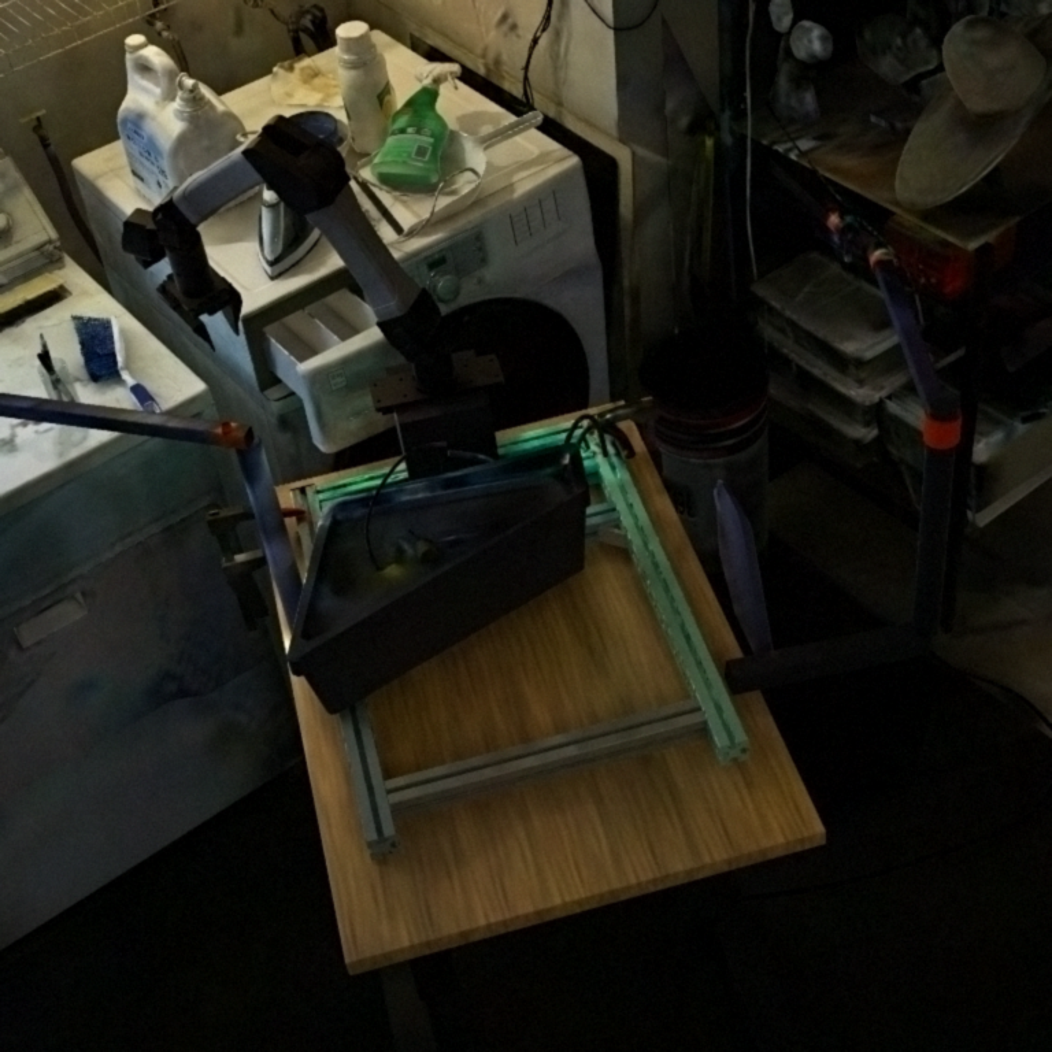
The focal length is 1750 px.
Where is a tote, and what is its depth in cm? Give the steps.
Pixel: (512, 540)
Edge pixels: (391, 485), (477, 631)
Size in pixels = √((477 − 391)² + (631 − 485)²) = 169 px
Real size ≈ 23.8 cm
Depth = focal length × real size / size in pixels = 1750 × 23.8 / 169 = 246.4 cm
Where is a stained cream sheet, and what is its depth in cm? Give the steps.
Pixel: (311, 91)
Edge pixels: (271, 78), (335, 80)
Size in pixels = √((335 − 271)² + (80 − 78)²) = 64 px
Real size ≈ 12.8 cm
Depth = focal length × real size / size in pixels = 1750 × 12.8 / 64 = 350.0 cm
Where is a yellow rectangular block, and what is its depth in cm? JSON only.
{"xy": [11, 296], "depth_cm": 304.3}
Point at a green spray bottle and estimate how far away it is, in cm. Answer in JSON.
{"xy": [418, 160], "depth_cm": 300.0}
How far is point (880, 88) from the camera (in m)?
3.262
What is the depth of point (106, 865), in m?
3.232
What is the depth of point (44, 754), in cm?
300.1
